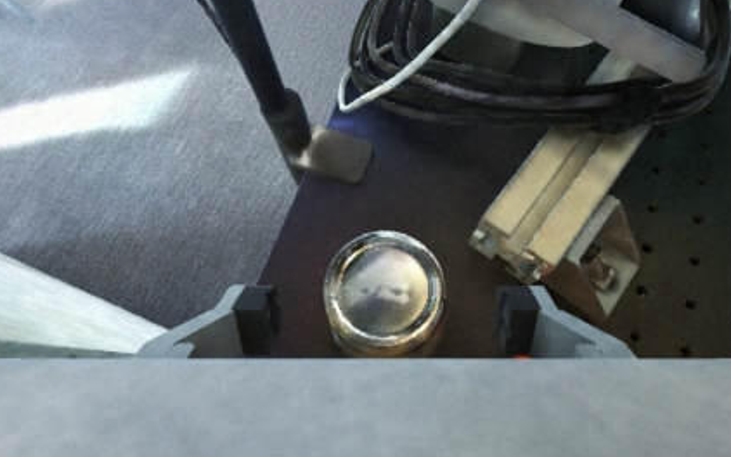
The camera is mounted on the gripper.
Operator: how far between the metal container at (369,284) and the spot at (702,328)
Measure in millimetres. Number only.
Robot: 179
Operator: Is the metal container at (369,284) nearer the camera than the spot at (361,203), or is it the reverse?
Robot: metal container at (369,284)
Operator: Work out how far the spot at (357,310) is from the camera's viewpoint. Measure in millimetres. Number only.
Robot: 156
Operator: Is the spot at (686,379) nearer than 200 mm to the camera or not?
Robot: yes
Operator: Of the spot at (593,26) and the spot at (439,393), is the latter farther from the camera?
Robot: no
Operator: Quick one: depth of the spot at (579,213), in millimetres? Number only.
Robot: 181
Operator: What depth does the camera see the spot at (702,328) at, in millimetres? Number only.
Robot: 194
